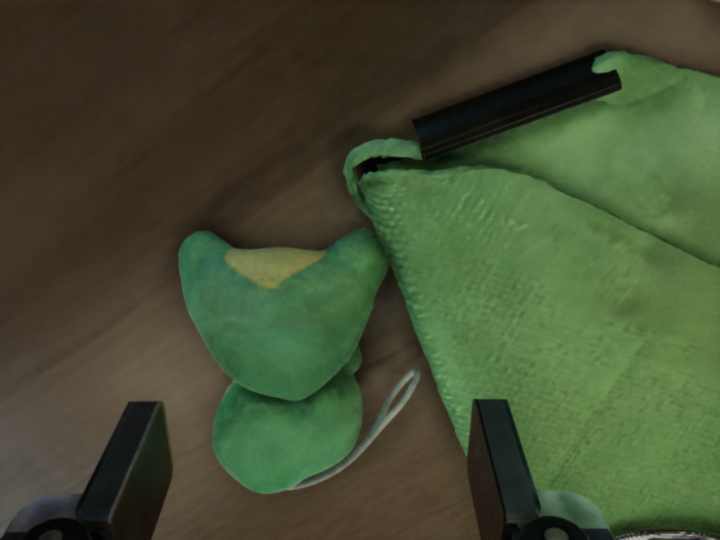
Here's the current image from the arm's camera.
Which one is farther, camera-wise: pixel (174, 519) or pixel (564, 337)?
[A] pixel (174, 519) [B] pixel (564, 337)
[A]
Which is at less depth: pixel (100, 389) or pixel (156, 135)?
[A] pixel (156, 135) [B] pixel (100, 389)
[A]
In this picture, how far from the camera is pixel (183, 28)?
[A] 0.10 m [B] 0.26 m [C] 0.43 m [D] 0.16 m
[D]
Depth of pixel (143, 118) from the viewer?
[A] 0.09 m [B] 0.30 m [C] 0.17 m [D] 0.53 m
[C]
